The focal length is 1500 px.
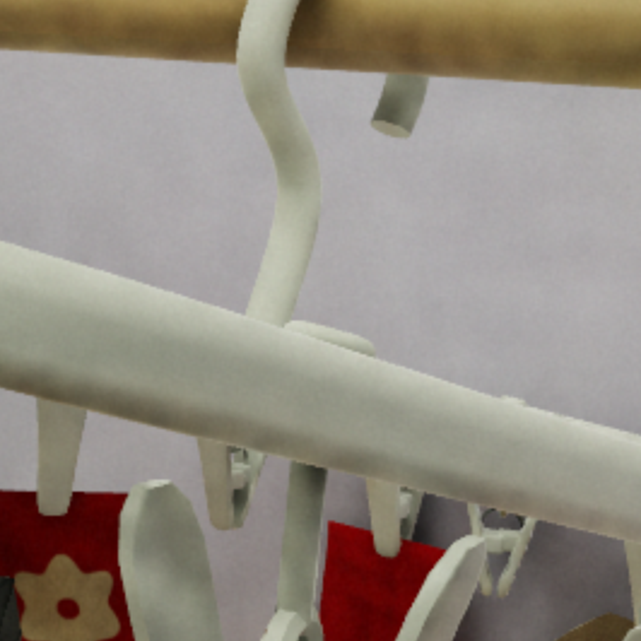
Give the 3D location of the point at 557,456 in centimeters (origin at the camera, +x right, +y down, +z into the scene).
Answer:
(2.7, 1.5, 16.7)

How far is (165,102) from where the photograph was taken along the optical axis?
668 mm

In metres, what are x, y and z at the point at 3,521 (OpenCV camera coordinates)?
(-0.106, 0.068, 0.510)

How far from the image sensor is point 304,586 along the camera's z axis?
0.156 m

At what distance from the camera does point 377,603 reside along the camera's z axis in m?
0.579

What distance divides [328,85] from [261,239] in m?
0.071

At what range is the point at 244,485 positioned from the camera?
1.842 ft

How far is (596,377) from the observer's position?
21.20 inches

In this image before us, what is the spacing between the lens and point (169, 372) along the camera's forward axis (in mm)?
131

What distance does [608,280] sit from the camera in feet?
1.756

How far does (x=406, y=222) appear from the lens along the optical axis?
23.20 inches

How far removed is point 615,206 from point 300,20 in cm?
21.7

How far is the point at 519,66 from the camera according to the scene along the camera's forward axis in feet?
1.044

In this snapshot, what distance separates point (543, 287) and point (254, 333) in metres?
0.424

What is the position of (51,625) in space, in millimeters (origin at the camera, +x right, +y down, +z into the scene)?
(-93, 105, 522)
